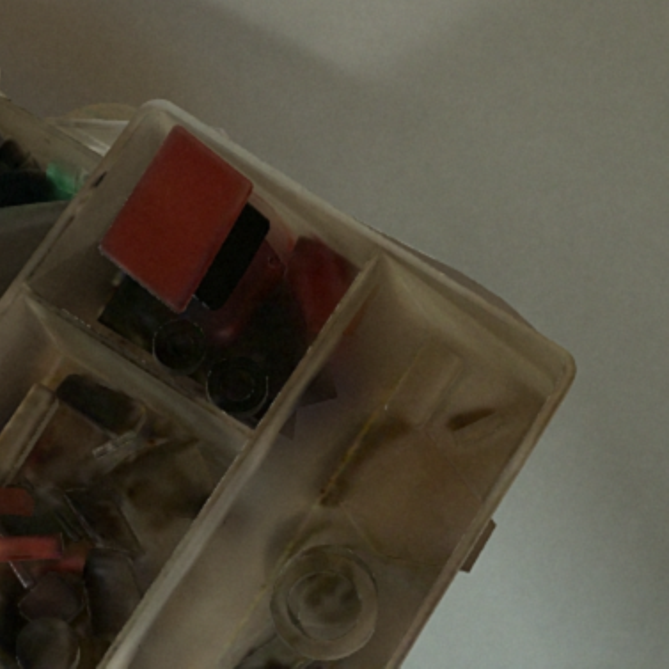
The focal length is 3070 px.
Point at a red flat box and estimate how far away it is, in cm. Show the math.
Pixel: (199, 210)
Edge pixels: (133, 190), (221, 246)
Apparent size = √((221 - 133)² + (246 - 190)²) = 104 px
Physical size ≈ 3.1 cm
Distance = focal length × physical size / apparent size = 3070 × 3.1 / 104 = 91.5 cm
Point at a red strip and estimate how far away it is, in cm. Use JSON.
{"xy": [4, 545], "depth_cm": 87.8}
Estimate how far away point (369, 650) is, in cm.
88.3
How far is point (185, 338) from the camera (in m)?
0.905
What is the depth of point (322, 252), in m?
0.911
